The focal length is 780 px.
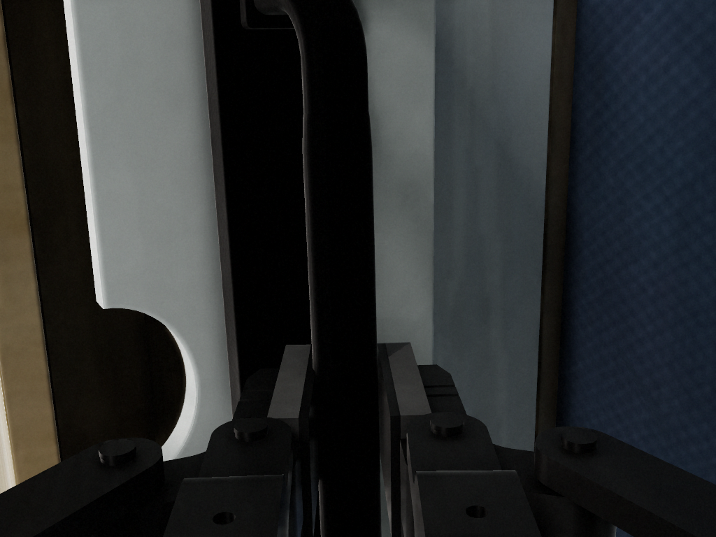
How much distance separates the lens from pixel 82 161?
150 mm

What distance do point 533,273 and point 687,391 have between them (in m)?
0.072

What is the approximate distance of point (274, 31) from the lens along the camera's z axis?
0.485ft

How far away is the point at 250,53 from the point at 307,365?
60 mm

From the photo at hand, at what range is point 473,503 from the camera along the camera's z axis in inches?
3.41

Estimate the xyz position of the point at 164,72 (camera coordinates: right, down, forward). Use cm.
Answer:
(-3.7, -3.8, 14.8)

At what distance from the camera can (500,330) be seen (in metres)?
0.307

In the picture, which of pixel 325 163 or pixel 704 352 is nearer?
pixel 325 163

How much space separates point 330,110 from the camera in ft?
0.417

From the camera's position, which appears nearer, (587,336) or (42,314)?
(42,314)

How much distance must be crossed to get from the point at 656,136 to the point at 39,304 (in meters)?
0.205

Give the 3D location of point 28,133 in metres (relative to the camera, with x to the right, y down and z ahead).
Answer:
(-0.146, -0.060, 0.344)

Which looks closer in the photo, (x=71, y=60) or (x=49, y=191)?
(x=71, y=60)

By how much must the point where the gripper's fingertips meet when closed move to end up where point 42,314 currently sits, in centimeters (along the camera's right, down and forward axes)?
(-8.8, -1.3, 6.7)

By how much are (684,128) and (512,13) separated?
0.072 m

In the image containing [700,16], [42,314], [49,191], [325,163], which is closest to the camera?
[325,163]

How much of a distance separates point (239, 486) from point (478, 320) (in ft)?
0.715

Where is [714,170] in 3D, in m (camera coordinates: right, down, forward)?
(0.114, -0.031, 0.249)

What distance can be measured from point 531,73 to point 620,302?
9.1cm

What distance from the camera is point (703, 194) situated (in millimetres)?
253

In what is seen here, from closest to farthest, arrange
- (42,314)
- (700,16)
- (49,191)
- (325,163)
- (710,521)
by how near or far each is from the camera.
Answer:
1. (710,521)
2. (325,163)
3. (42,314)
4. (700,16)
5. (49,191)

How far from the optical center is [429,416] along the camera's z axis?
120mm

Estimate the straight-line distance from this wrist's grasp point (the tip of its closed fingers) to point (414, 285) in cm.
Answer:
4.4

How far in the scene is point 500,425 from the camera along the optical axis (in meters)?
0.318

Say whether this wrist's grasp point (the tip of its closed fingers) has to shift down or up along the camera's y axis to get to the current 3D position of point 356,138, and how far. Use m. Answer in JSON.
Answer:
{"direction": "up", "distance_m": 0.048}

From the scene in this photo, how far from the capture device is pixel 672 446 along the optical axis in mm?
279

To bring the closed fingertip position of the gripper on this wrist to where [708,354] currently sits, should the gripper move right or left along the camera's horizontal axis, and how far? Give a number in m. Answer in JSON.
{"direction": "right", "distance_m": 0.119}
